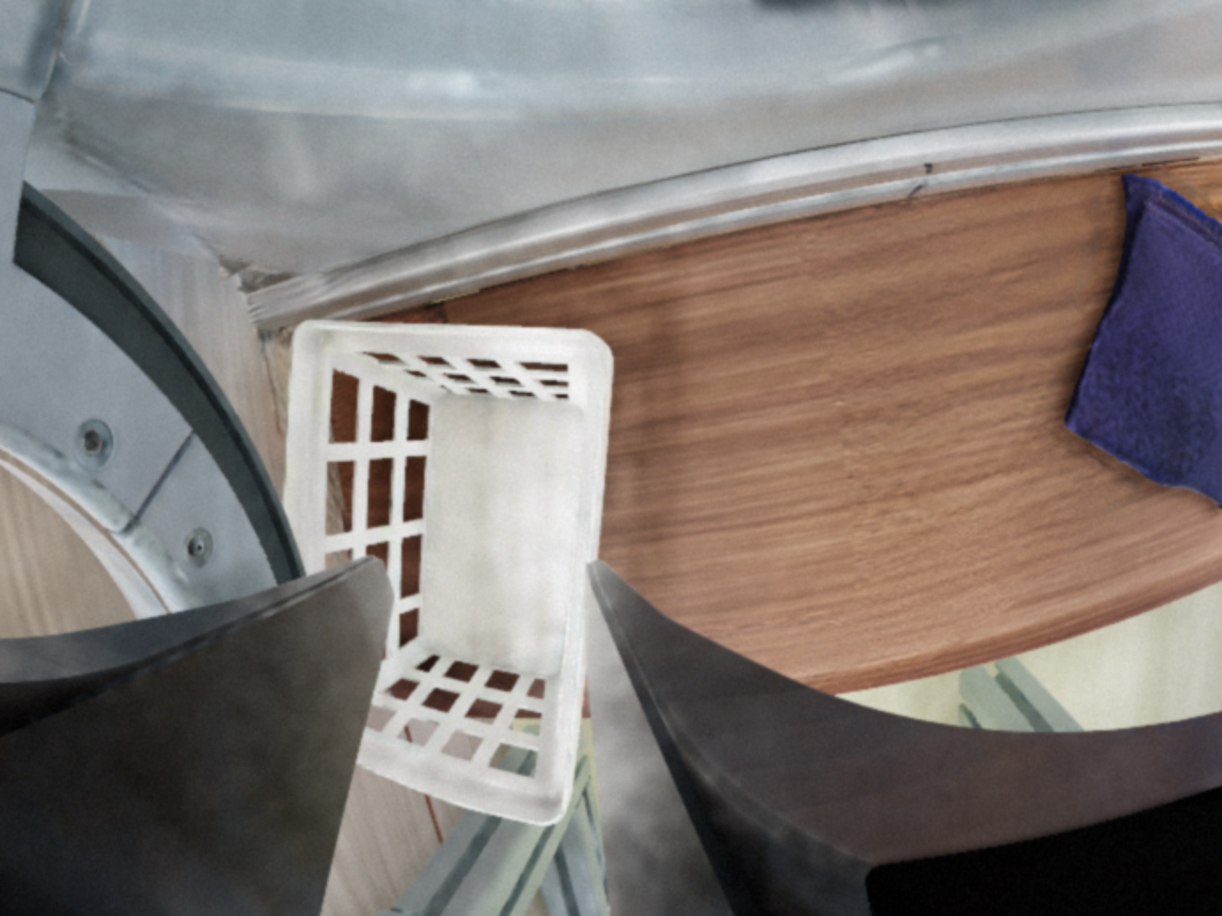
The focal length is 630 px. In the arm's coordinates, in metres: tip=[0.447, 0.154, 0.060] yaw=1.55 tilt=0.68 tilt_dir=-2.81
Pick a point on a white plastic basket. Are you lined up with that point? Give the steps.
White plastic basket: at (531, 534)
Going straight down, the gripper lands at: (581, 505)
Error right in the image: about -0.032 m
Error up in the image: about -0.023 m
Image right, in the arm's axes = (cos(yaw), sin(yaw)) = (cos(1.55), sin(1.55)) = (0.021, 1.000)
Image up, in the arm's axes = (-sin(yaw), cos(yaw)) = (-1.000, 0.021)
Move = error right * image right + error up * image up = -0.032 * (0.021, 1.000) + (-0.023) * (-1.000, 0.021) = (0.022, -0.032) m
Target = tip + move = (0.447, 0.154) + (0.022, -0.032) = (0.469, 0.122) m
Distance to move = sqrt(0.022^2 + (-0.032)^2) = 0.039 m
Lined up (within 0.02 m)? 0.039 >= 0.02, so no
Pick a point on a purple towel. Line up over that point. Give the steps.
Purple towel: at (1205, 347)
Going straight down, the gripper lands at: (581, 505)
Error right in the image: about 0.238 m
Error up in the image: about 0.046 m
Image right, in the arm's axes = (cos(yaw), sin(yaw)) = (cos(1.55), sin(1.55)) = (0.021, 1.000)
Image up, in the arm's axes = (-sin(yaw), cos(yaw)) = (-1.000, 0.021)
Move = error right * image right + error up * image up = 0.238 * (0.021, 1.000) + 0.046 * (-1.000, 0.021) = (-0.041, 0.239) m
Target = tip + move = (0.447, 0.154) + (-0.041, 0.239) = (0.406, 0.393) m
Distance to move = sqrt((-0.041)^2 + 0.239^2) = 0.242 m
Lined up before moving (within 0.02 m)? 0.242 >= 0.02, so no
